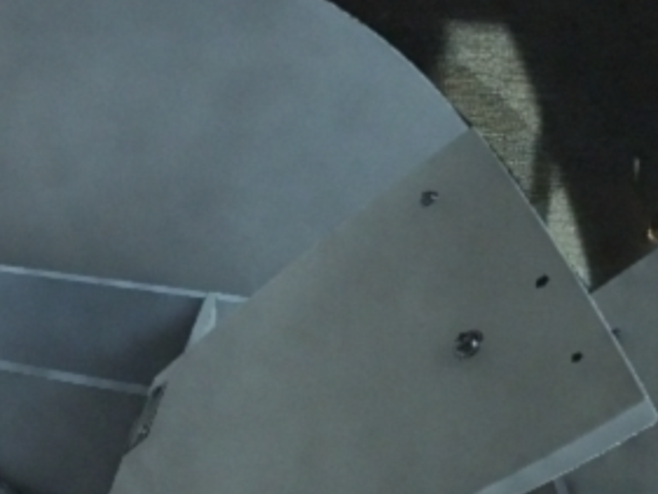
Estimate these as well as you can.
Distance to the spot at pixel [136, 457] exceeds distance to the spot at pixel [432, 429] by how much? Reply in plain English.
The depth of the spot at pixel [136, 457] exceeds that of the spot at pixel [432, 429] by 13.0 centimeters.

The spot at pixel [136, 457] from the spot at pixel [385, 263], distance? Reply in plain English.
Measured in 3D, the distance from the spot at pixel [136, 457] to the spot at pixel [385, 263] is 16.1 centimeters.

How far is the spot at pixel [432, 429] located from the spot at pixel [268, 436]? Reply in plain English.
Between the spot at pixel [432, 429] and the spot at pixel [268, 436], the distance is 7.1 centimeters.

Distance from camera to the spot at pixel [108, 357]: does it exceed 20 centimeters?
Yep.

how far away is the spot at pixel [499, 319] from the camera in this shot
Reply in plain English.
Looking through the camera, the spot at pixel [499, 319] is about 13.1 centimeters away.

